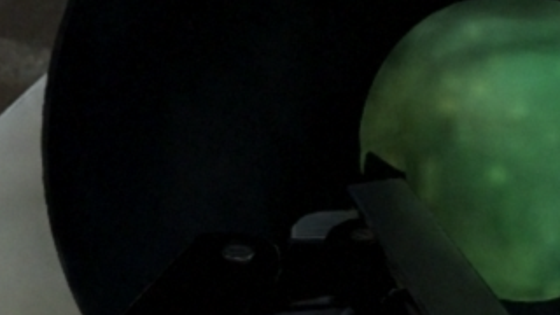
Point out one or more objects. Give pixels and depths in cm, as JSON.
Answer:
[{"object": "green toy food", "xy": [515, 83], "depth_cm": 13.2}]

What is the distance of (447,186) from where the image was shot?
5.55 inches

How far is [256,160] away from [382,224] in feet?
0.310

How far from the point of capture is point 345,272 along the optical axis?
114 mm

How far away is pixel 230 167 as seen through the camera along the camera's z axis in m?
0.197

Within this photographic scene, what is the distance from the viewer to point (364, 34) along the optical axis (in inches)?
7.55

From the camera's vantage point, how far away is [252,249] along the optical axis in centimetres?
11.9

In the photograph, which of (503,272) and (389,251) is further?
(503,272)

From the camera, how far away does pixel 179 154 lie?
0.185 metres

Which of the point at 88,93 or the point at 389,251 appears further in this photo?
the point at 88,93

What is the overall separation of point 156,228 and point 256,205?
1.22 inches

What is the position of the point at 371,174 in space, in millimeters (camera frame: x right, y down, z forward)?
(17, 3, 148)

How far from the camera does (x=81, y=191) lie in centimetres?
15.4

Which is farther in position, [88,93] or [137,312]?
[88,93]

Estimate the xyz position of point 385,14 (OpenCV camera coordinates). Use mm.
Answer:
(24, -33, 189)

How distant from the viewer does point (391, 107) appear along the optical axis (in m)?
0.149

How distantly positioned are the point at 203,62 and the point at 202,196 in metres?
0.031

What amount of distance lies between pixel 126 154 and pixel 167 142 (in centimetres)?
1.4
